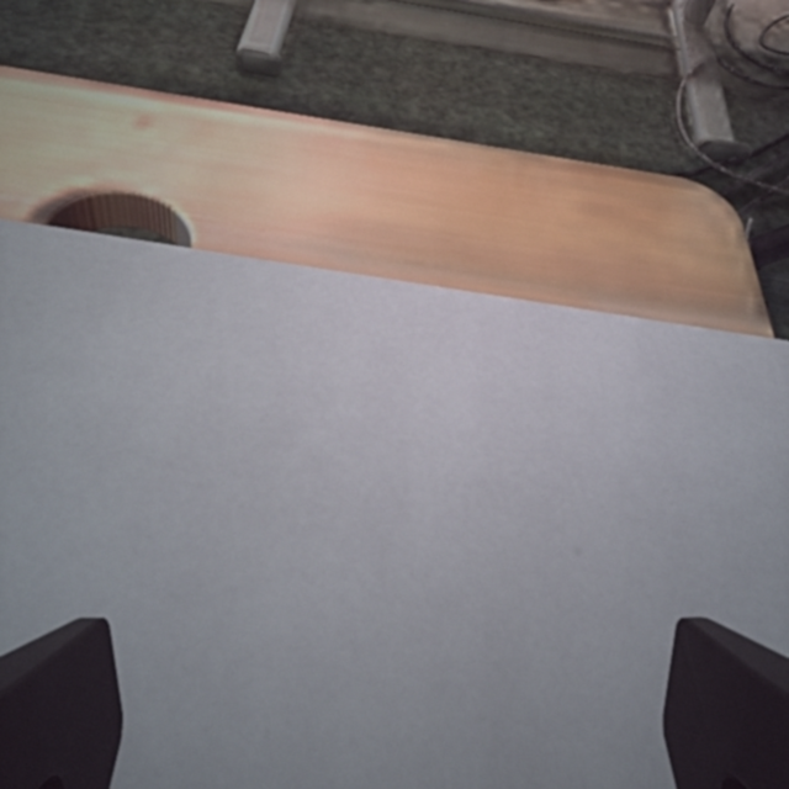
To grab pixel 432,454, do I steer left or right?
Right
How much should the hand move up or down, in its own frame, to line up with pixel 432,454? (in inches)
Down by 1.9 in
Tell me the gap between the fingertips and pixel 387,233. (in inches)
Around 9.9 in
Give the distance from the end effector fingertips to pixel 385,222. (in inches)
Around 10.1 in
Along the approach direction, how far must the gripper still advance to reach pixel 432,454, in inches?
Around 6.0 in
